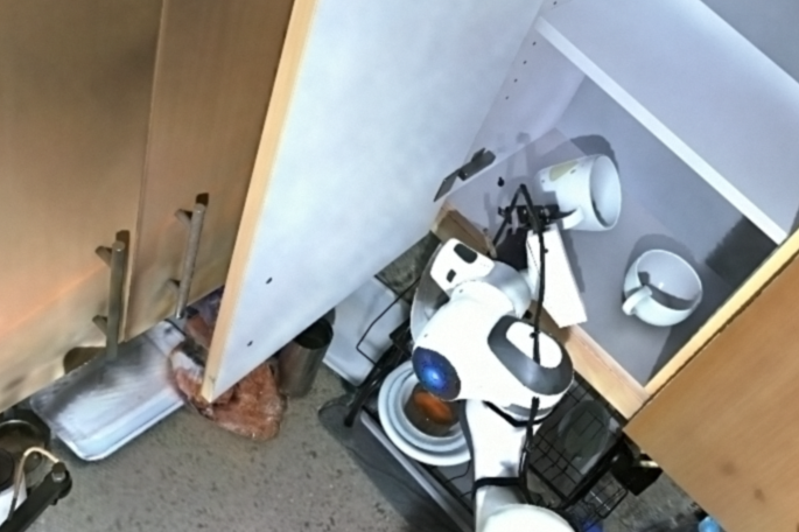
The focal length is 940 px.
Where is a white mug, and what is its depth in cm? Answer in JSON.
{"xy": [588, 186], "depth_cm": 128.3}
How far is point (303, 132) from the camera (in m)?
0.795
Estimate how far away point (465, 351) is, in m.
1.054
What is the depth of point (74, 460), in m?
1.584
